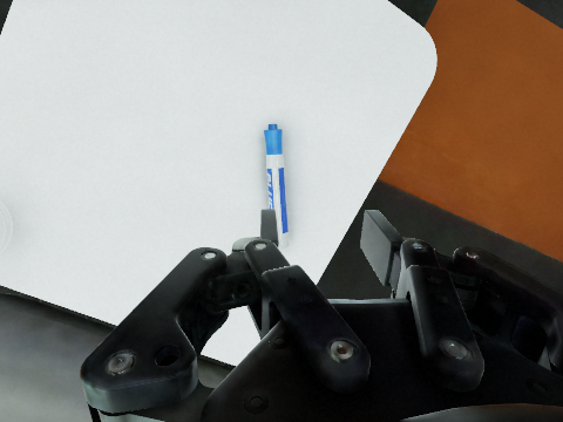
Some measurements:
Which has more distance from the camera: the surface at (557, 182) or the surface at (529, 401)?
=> The surface at (557, 182).
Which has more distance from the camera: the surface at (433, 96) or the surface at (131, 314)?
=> The surface at (433, 96).
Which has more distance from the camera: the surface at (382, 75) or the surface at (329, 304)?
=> The surface at (382, 75).
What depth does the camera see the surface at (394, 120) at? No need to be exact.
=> 33 cm.
